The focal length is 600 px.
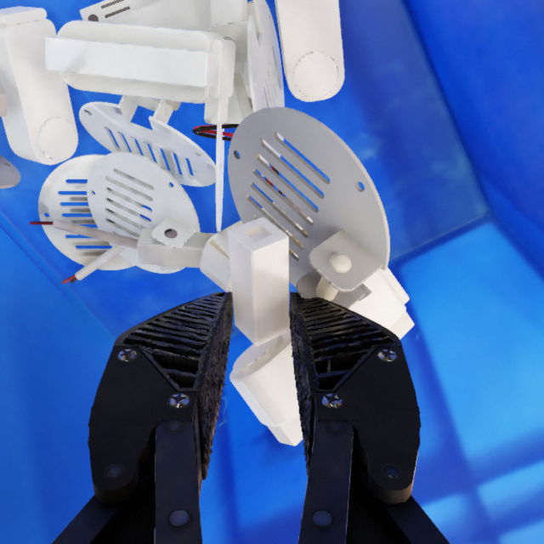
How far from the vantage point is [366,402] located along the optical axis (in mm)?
137

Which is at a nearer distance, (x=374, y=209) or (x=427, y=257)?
(x=374, y=209)

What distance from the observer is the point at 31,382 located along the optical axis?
1.007 ft

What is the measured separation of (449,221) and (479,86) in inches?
4.85

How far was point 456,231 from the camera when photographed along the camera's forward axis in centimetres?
36.3

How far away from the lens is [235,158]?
215mm

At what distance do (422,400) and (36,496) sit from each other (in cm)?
18.6

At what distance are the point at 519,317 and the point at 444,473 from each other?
0.292 ft

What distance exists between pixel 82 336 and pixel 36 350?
4.4 cm

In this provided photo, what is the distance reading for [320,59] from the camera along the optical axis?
0.276 meters

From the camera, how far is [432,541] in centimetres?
10.8

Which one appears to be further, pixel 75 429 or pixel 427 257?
pixel 427 257

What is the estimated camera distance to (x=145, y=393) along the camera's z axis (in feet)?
0.459

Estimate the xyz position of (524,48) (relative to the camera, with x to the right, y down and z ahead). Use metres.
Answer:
(0.079, -0.070, 0.185)

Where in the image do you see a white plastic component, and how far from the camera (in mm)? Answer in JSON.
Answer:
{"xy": [313, 59], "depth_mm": 276}

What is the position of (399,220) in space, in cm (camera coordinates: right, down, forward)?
(7.7, -3.1, 36.0)

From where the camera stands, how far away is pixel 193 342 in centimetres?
16.0

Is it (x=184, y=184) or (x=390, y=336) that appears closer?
(x=390, y=336)
